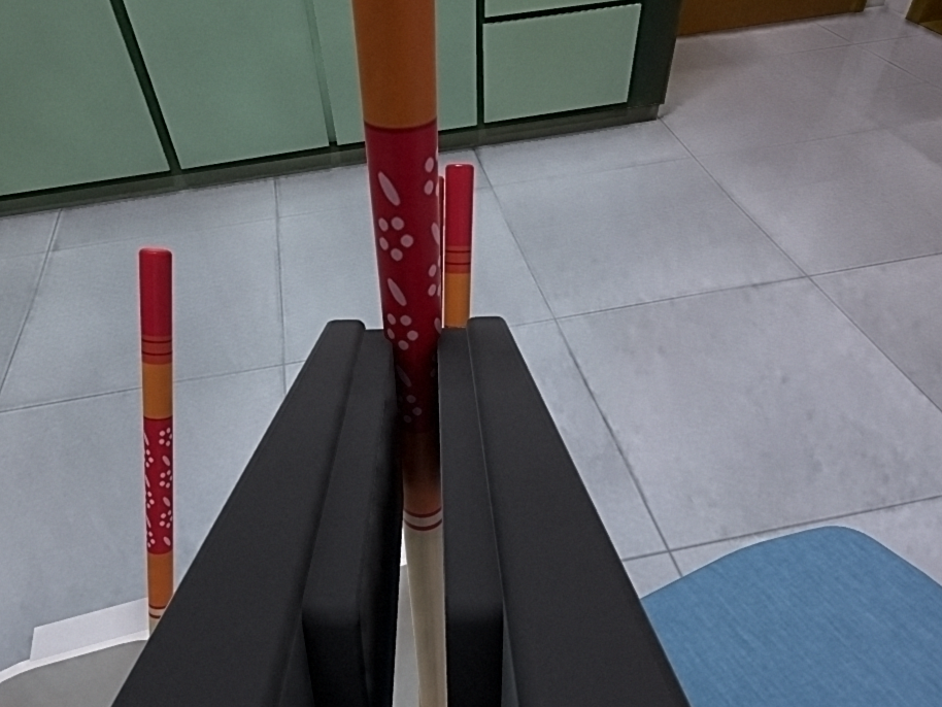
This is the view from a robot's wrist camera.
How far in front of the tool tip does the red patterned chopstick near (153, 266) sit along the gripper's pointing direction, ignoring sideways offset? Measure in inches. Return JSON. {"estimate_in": 2.5}
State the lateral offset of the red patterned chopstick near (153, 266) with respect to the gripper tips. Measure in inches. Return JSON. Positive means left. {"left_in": 2.1}
